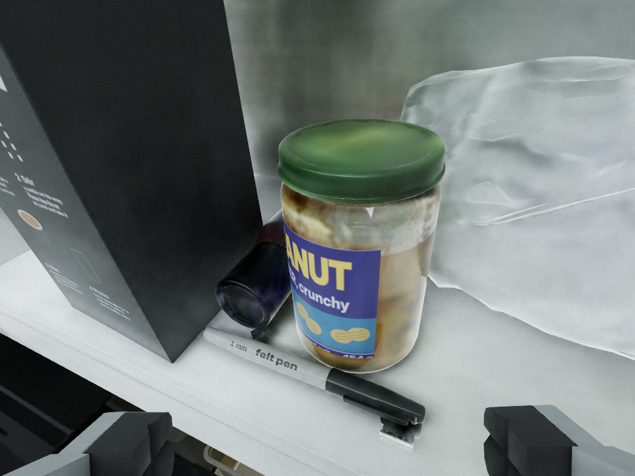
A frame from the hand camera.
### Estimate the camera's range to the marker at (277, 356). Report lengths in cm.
The depth is 20.1 centimeters.

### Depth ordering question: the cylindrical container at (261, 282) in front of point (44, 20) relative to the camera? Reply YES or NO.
NO

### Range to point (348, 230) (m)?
0.143 meters.

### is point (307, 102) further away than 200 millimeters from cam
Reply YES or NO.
YES

